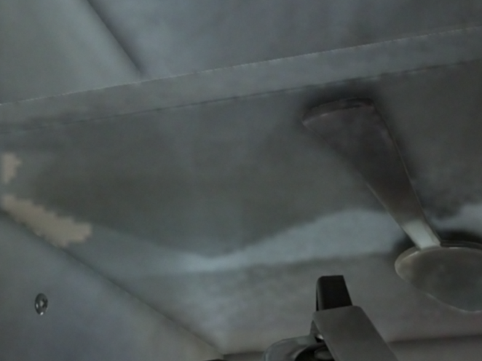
Up or down in my own frame, to aim at point 273,151? Answer in JSON.
=> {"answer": "up"}
Range to the spoon? (Unit: millimeters) Answer in JSON.
=> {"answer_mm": 168}
In the wrist camera image, what side-to-side and up-down translation aligns the tool tip with point 86,61? (Unit: millimeters) Answer in JSON. Positive means right and down.
=> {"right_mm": -115, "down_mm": -53}
State the distance between the gripper fingertips and point 52,346. (Unit: millimeters) Answer in JSON.
=> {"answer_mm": 130}
How far should I advance the hand so its fingertips are level with point 86,61? (Unit: millimeters) Answer in JSON.
=> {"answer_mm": 125}
The spoon on the left side of the tool? Answer in JSON.
=> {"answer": true}
